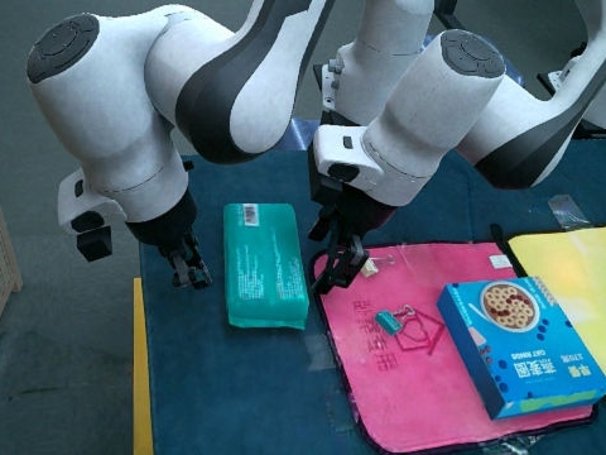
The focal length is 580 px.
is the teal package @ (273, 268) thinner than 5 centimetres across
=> no
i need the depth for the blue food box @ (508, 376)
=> 64.5 centimetres
